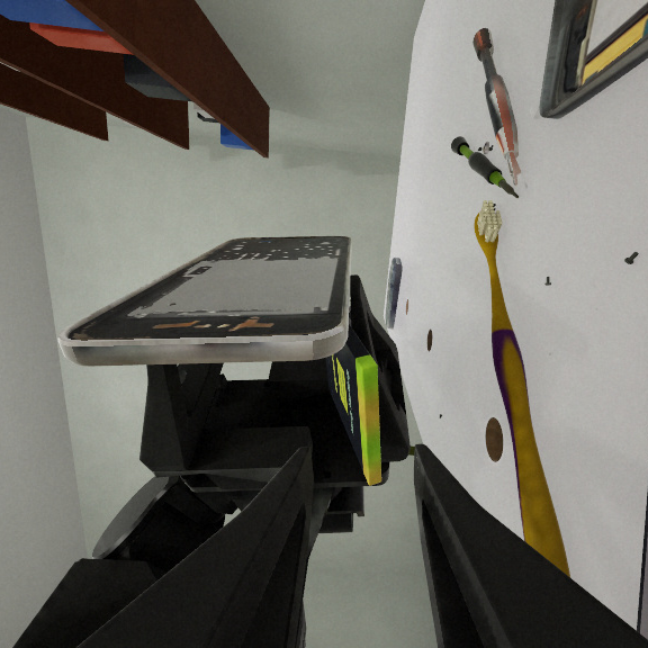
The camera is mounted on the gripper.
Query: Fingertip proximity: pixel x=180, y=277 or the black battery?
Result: The black battery.
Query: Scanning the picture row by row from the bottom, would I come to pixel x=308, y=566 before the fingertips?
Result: Yes.
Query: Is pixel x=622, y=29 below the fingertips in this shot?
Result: No.
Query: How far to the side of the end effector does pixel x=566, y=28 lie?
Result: 3.3 inches to the right.
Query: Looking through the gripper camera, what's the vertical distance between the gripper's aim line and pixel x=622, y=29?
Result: 4.8 inches up.
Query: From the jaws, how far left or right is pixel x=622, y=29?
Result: 3.3 inches to the right.
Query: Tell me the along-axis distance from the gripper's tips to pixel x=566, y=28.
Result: Approximately 3.8 inches.
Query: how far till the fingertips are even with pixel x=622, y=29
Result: Approximately 2.3 inches.
